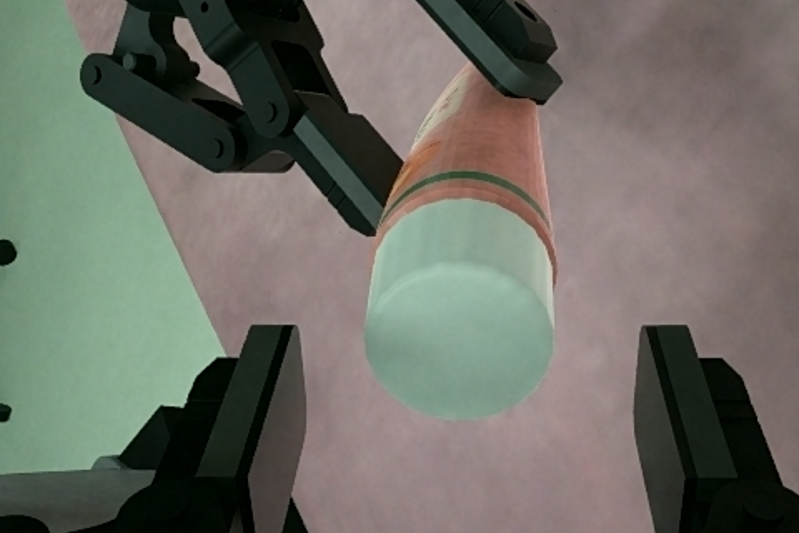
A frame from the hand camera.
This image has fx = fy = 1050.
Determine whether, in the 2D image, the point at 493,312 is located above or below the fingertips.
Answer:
above
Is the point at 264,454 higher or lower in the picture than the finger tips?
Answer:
lower
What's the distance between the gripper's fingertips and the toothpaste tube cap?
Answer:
~13 mm
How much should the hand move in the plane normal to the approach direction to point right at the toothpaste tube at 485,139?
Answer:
3 mm to the right; 19 mm up
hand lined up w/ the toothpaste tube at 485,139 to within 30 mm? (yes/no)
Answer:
yes
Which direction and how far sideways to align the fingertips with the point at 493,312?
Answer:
4 mm to the right
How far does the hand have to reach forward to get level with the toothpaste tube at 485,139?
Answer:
~53 mm
